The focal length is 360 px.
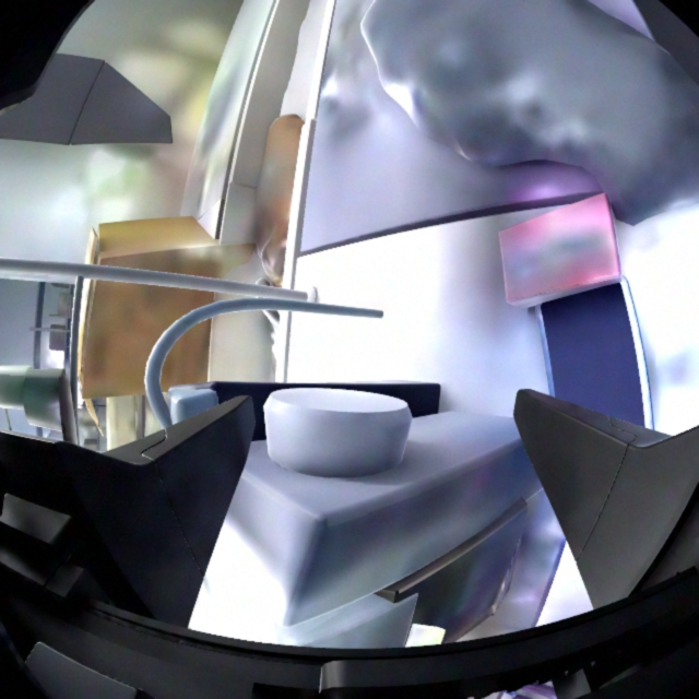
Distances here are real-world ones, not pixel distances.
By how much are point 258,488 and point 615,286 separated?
243 mm

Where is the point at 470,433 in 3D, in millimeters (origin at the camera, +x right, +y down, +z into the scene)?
(75, 52, 212)

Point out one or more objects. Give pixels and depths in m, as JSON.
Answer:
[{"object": "long thin rod", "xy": [134, 276], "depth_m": 0.328}, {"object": "short grey cylinder", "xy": [357, 423], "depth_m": 0.136}, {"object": "pink rectangular block", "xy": [571, 236], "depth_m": 0.198}]

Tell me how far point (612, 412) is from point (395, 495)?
0.561 ft

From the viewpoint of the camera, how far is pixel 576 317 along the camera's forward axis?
0.215 metres

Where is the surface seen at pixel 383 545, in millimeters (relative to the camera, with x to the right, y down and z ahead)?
(13, 75, 122)

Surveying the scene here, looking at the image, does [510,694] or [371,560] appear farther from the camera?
[510,694]

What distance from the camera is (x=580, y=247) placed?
0.194 m

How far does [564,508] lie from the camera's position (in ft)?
0.252

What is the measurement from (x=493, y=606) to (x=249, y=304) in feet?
0.984

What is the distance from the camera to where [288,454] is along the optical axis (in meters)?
0.142

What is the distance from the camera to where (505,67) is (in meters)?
0.211

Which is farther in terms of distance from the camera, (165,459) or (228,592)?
(228,592)

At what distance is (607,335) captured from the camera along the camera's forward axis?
0.196 m

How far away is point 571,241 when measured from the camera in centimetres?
19.8

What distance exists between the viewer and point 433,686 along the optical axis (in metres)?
0.022

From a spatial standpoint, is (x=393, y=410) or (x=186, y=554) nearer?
(x=186, y=554)

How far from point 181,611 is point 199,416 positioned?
50 mm
